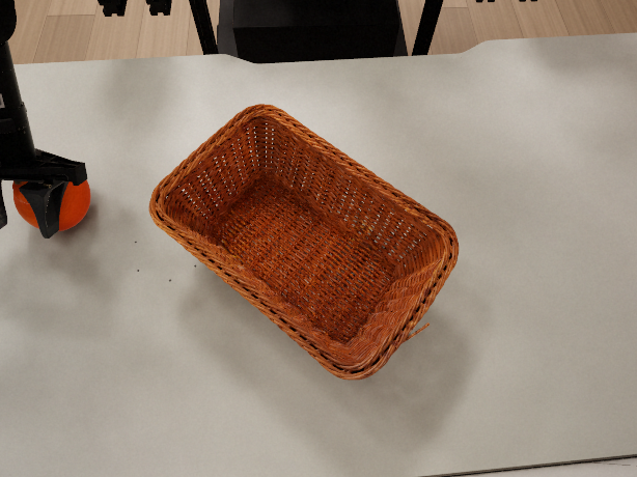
Query: How far is point x=231, y=291 beyond the brown wicker basket at x=374, y=334 as seen from the camera, in cm? A rough figure will do.
Result: 8
Query: Estimate how far point x=141, y=162 lies from the brown wicker basket at x=374, y=334 in the physical scene. [cm] A rough figure will do.
Result: 39
Query: Does point x=141, y=162 sit beyond the 30 cm mark from the camera? (yes/no)
Result: yes
Query: does point x=449, y=220 sit closer to the lens than point x=446, y=46 does
(yes/no)
Result: yes
Query: Which is nearer to us in this shot, point x=14, y=301 or point x=39, y=38?
Result: point x=14, y=301
